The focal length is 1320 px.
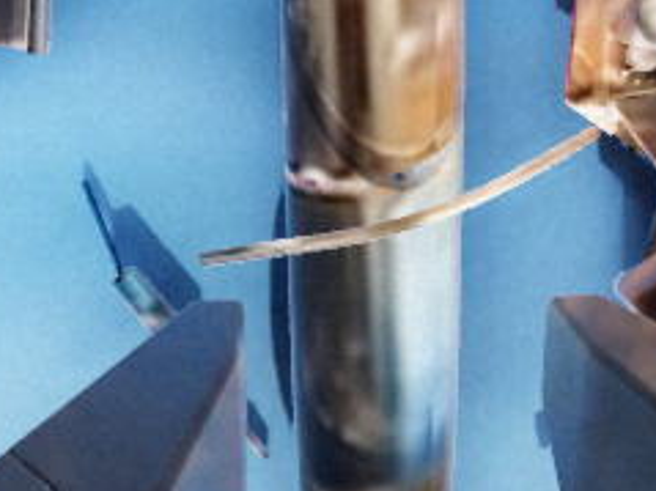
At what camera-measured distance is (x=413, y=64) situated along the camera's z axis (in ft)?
0.393

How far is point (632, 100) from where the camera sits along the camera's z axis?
0.426 feet

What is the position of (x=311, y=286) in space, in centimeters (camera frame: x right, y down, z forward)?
(-0.2, 0.4, 12.6)

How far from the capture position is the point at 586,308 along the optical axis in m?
0.104

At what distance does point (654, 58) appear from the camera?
0.129m

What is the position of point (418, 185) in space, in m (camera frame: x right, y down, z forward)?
(0.008, -0.006, 0.122)

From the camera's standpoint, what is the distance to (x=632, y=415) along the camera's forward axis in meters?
0.088

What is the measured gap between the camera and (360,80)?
4.70 inches

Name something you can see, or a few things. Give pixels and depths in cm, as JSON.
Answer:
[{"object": "loose resistor", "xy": [155, 303], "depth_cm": 13.8}]

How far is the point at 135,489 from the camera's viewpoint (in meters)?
0.071

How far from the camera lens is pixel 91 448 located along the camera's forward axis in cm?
7.6
